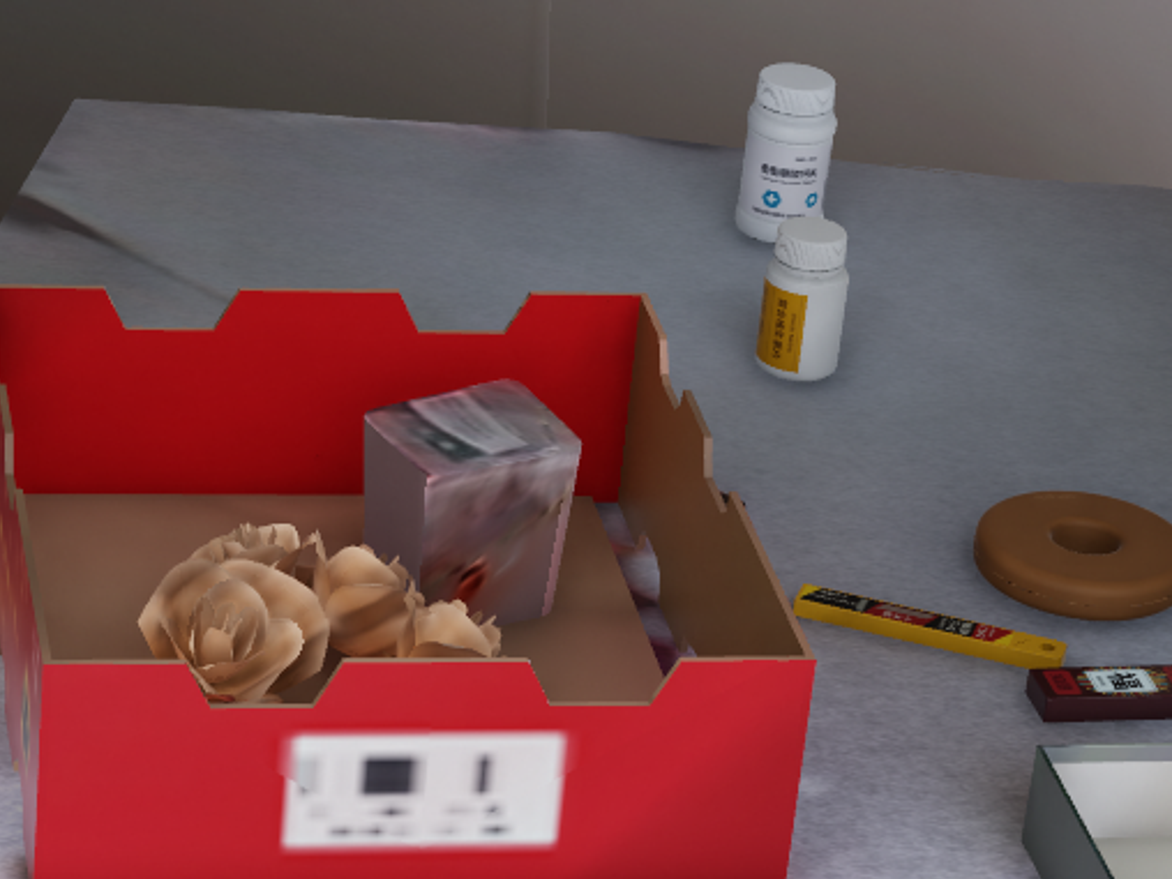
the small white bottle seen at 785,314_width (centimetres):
4
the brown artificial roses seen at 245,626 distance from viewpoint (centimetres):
161
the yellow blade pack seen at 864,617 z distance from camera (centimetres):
174
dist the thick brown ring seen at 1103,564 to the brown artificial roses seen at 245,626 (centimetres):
36
